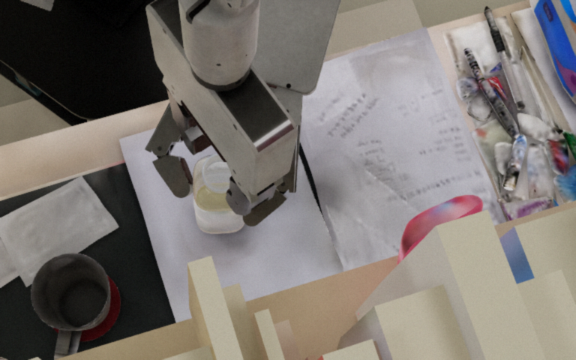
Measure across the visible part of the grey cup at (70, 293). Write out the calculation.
Actual size ~ 8.7 cm
Opposite edges: (56, 256), (85, 329)
Size in pixels = sqrt((85 - 56)**2 + (329 - 256)**2) = 79 px
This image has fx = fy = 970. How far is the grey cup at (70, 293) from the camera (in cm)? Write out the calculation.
Depth = focal length * actual size / size in pixels = 970 * 8.7 / 79 = 106.8 cm
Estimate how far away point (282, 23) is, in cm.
107.9
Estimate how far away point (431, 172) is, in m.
1.225
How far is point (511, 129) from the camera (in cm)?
123.4
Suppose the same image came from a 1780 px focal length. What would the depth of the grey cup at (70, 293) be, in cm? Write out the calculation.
Depth = focal length * actual size / size in pixels = 1780 * 8.7 / 79 = 196.0 cm
